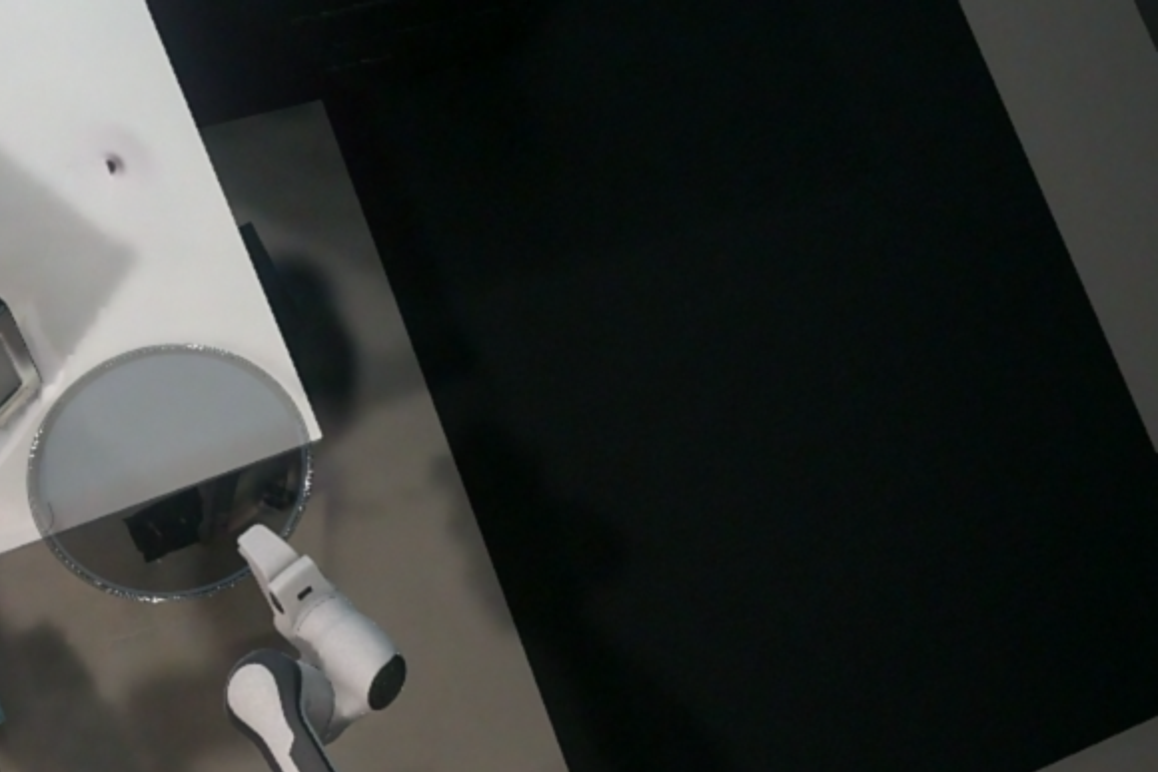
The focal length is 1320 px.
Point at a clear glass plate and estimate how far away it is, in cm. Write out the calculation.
Location: (196, 465)
Opposite edges: (70, 572), (269, 373)
Span in the image = √((269 − 70)² + (572 − 373)²) = 281 px
Physical span ≈ 37.7 cm
Distance = focal length × physical span ÷ span in the image = 1320 × 37.7 ÷ 281 = 177.1 cm
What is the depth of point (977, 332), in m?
3.016
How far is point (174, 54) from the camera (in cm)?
235.9
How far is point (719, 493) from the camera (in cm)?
279.4
